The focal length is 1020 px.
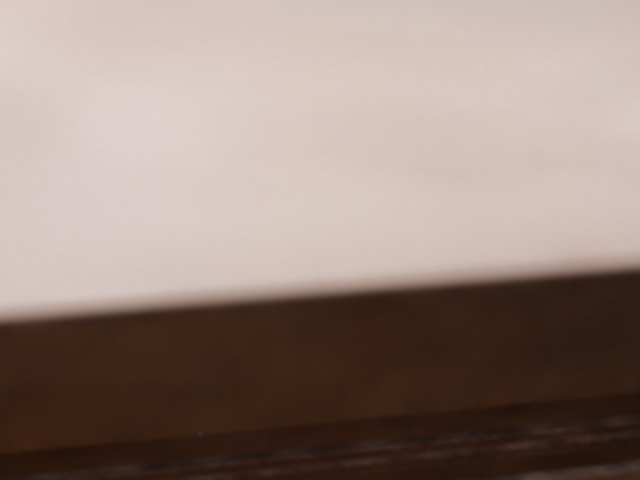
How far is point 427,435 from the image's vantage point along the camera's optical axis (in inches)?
3.74

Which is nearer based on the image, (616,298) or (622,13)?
(616,298)

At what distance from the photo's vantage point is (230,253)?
0.270ft

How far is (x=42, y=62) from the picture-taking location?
4.07 inches

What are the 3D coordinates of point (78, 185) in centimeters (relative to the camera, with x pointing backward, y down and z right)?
(-8.8, -0.5, -2.1)

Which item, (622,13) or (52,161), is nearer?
(52,161)

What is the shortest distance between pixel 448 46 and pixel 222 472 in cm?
5.0

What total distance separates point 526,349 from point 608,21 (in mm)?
44

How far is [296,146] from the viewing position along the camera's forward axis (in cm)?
9.4

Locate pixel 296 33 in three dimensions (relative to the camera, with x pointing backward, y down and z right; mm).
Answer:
(-109, -22, -3)

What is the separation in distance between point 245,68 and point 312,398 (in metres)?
0.035

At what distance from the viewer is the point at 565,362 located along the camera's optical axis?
9.0 centimetres

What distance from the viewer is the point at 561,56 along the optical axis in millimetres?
108

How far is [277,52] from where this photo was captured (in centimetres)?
10.6

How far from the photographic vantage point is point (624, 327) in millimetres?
89

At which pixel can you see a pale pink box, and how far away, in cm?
(499, 290), 8.3 cm
